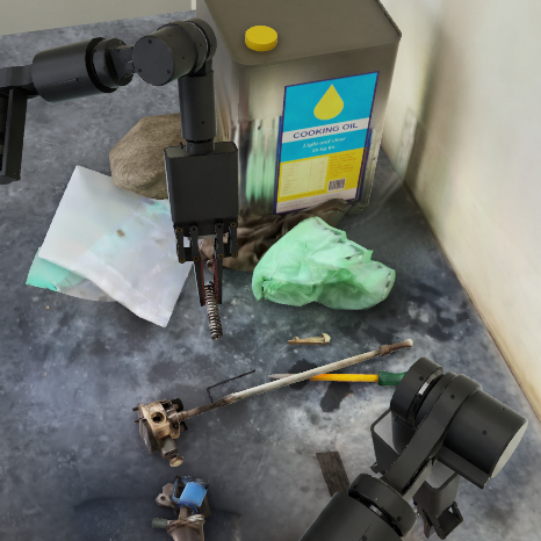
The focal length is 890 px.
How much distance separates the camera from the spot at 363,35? ~1.24 m
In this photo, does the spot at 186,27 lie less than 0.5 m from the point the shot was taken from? no
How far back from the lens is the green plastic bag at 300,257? ~1.25 m
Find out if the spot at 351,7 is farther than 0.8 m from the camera yes
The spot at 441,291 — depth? ~1.38 m
